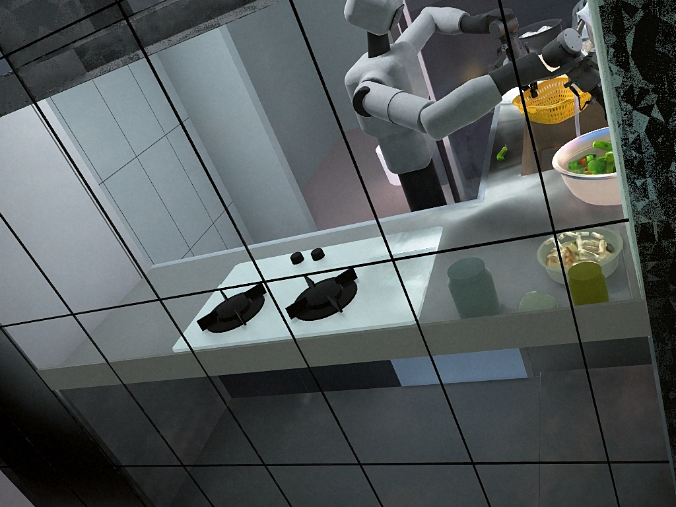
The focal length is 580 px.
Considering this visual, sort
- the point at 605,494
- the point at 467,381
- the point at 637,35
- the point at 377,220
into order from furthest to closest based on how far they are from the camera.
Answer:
1. the point at 467,381
2. the point at 605,494
3. the point at 377,220
4. the point at 637,35

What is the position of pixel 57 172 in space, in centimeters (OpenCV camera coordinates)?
(-93.4, -27.0, 192.8)

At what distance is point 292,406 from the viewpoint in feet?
7.501

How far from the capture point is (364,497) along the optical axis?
179.3 centimetres

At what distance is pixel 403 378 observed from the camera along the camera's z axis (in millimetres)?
2129

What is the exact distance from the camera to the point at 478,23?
6.656 feet

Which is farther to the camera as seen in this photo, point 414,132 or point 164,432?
point 164,432

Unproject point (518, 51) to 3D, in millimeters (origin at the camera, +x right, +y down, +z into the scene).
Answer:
(620, -695, 1985)

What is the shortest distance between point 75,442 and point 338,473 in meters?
0.886

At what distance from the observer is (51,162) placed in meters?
1.911

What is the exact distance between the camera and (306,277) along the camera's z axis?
1580 mm

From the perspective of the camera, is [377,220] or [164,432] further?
[164,432]

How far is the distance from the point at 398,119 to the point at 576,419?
1.045 m

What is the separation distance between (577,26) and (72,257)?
68.73 inches

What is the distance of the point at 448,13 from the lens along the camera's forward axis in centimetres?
210.6

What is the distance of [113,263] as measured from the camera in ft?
6.810

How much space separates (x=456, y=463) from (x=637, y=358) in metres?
0.789
